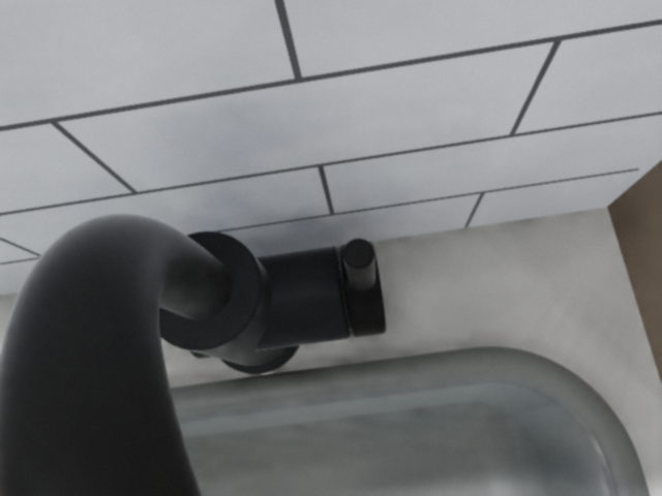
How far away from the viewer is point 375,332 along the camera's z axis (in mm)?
151

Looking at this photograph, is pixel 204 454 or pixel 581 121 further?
pixel 204 454

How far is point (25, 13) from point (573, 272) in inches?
7.25

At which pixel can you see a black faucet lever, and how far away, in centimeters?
(363,306), 14.4 centimeters

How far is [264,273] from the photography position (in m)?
0.141

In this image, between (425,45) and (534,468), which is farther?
(534,468)

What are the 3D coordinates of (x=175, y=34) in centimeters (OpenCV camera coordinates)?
(-2.5, -3.5, 8.3)

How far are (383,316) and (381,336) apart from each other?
4.7 centimetres

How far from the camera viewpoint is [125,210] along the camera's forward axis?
0.146 metres

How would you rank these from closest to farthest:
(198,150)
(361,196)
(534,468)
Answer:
(198,150)
(361,196)
(534,468)

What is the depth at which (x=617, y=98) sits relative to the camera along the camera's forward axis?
120 millimetres

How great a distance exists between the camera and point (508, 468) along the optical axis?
228 mm

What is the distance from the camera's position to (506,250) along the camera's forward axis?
0.644ft

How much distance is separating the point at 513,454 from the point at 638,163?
0.137 m

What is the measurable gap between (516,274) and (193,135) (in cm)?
13.3

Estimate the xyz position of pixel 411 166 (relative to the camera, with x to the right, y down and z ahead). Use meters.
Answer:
(0.022, -0.023, 0.142)

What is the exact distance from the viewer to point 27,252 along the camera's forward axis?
16.8 cm

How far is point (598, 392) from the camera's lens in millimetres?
179
